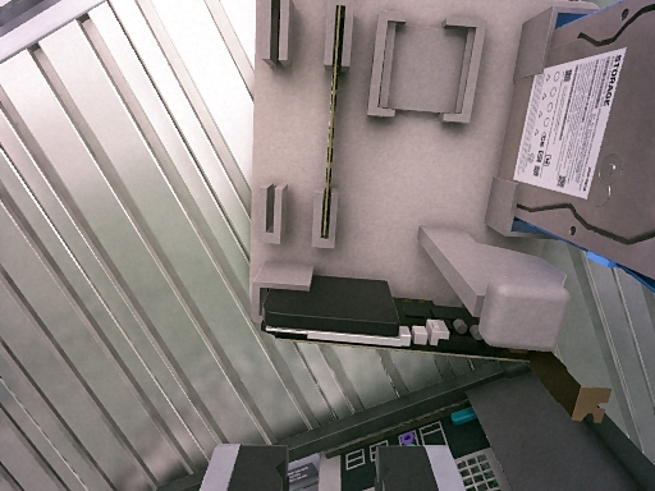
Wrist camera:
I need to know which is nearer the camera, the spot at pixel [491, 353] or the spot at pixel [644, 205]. The spot at pixel [644, 205] is nearer the lens.
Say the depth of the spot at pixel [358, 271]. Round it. It's 29 cm away.
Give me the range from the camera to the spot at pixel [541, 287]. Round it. The camera is 15 cm from the spot at pixel [541, 287].
